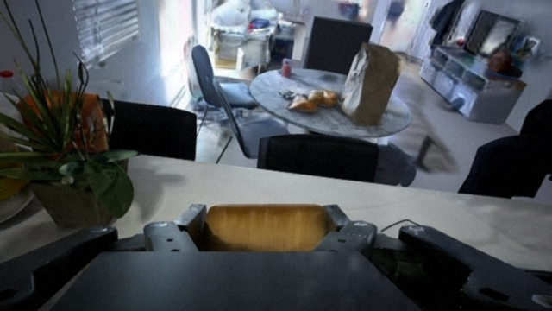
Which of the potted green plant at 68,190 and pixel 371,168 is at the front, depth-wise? the potted green plant at 68,190
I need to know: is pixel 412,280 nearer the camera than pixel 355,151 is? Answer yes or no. yes
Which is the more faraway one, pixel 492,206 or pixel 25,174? pixel 492,206
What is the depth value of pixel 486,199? 106.9 centimeters
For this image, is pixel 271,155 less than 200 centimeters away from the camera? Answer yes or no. yes
